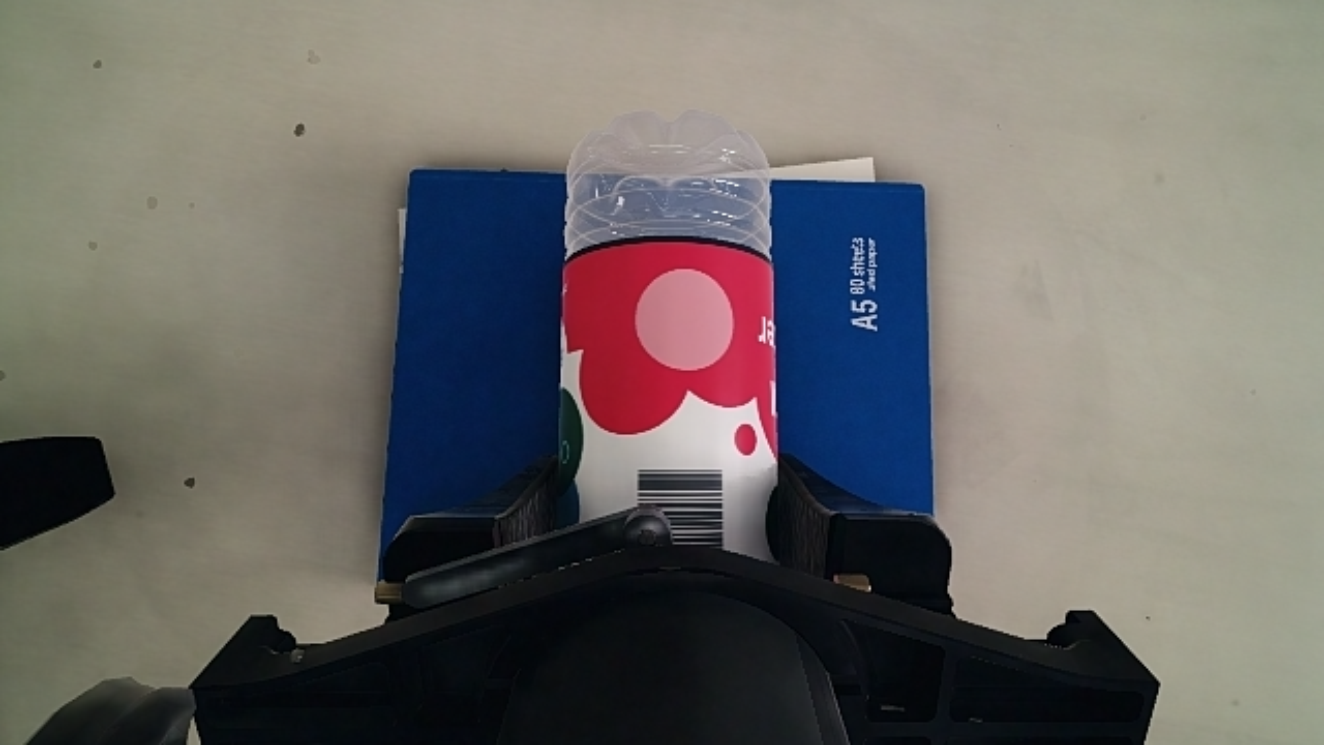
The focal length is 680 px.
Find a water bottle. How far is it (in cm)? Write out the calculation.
Location: (685, 199)
Opposite edges: (561, 337), (773, 337)
Apparent size = 773 - 561 = 212 px
Real size ≈ 5.8 cm
Depth = focal length · real size / apparent size = 680 · 5.8 / 212 = 18.6 cm
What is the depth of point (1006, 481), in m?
0.25
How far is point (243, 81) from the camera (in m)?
0.26
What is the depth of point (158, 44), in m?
0.26
